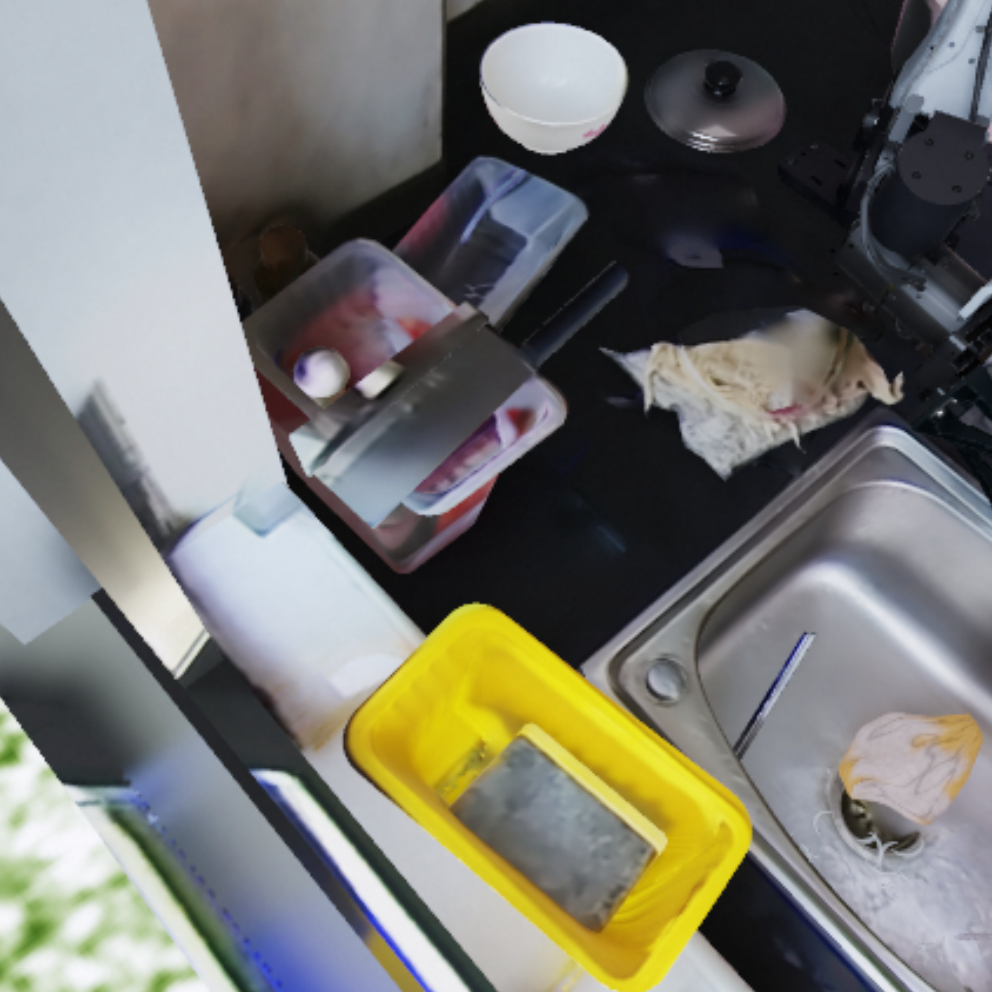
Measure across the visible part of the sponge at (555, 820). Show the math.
Actual span ≈ 11.0 cm
Edges: (489, 764), (634, 888)
Apparent span = sqrt((634 - 489)^2 + (888 - 764)^2) = 191 px
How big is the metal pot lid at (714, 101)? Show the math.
Actual span ≈ 15.9 cm
Edges: (644, 101), (785, 101)
Apparent span = 785 - 644 = 141 px
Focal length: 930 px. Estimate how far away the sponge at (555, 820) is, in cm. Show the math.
Depth = focal length * actual span / apparent span = 930 * 11.0 / 191 = 53.6 cm
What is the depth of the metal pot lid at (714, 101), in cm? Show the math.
Depth = focal length * actual span / apparent span = 930 * 15.9 / 141 = 104.9 cm
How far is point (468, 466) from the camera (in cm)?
67.9
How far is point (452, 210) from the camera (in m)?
0.933
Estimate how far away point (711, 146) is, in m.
1.043
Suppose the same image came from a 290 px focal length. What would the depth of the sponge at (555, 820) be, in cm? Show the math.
Depth = focal length * actual span / apparent span = 290 * 11.0 / 191 = 16.7 cm
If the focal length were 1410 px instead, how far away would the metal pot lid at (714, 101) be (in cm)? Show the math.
Depth = focal length * actual span / apparent span = 1410 * 15.9 / 141 = 159.0 cm
